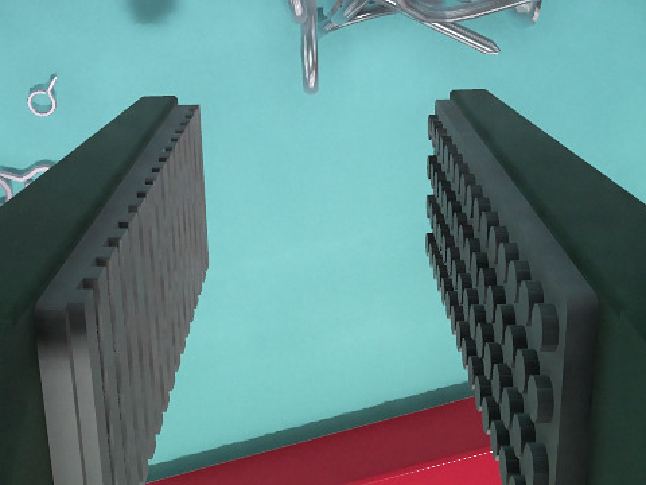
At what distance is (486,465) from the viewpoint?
0.209 metres

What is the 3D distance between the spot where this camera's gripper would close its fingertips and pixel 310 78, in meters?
0.025

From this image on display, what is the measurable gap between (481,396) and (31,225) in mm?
41

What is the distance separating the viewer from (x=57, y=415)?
6.1 centimetres

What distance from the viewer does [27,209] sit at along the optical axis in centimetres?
7.6

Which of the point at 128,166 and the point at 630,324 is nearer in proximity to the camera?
the point at 630,324

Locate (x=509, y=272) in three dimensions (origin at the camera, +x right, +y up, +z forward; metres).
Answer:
(0.014, -0.002, 0.071)

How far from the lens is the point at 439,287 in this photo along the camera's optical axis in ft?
0.372

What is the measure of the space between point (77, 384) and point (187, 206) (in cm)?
4.9

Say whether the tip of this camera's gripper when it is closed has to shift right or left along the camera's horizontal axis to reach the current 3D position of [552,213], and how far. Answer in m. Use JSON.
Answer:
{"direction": "right", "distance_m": 0.018}

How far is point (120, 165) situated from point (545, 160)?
0.039 metres

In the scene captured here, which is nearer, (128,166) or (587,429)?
(587,429)

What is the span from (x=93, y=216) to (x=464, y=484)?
0.505 feet

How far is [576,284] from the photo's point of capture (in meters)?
0.061

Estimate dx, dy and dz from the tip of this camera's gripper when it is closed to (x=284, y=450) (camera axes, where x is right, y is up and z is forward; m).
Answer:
(-0.008, -0.055, 0.099)

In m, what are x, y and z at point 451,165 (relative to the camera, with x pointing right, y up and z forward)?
(0.013, 0.008, 0.101)

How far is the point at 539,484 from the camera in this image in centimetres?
6.5

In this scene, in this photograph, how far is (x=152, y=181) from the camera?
8.8cm

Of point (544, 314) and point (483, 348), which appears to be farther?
point (483, 348)

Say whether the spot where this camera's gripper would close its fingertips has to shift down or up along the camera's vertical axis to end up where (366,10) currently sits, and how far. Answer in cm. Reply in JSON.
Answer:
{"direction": "up", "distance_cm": 3.4}

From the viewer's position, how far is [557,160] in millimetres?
87

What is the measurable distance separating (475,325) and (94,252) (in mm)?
36

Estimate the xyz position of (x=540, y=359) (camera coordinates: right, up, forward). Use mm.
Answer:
(15, -8, 67)

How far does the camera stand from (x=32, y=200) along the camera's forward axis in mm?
78
